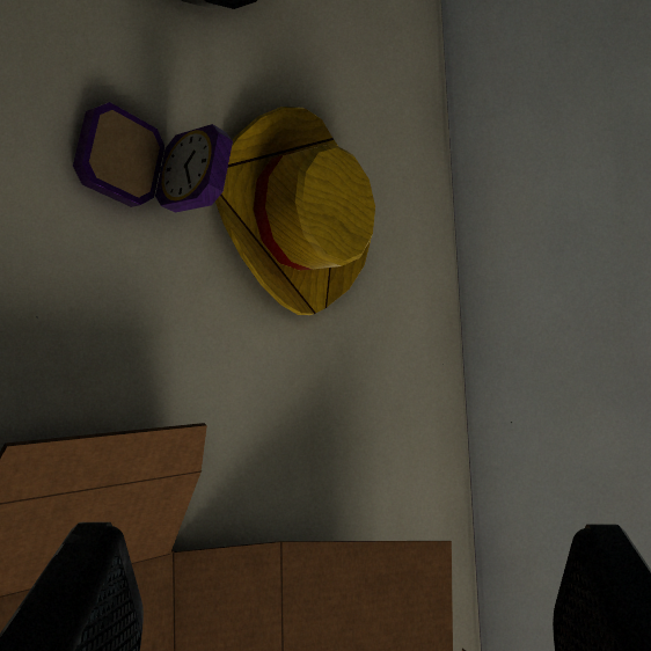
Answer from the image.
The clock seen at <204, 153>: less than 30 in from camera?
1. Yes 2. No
1.
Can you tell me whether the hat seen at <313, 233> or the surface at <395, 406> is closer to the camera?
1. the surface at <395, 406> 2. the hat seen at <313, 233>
2.
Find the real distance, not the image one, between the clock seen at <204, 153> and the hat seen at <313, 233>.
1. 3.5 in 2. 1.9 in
1.
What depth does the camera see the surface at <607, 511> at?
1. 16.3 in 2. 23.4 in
2.
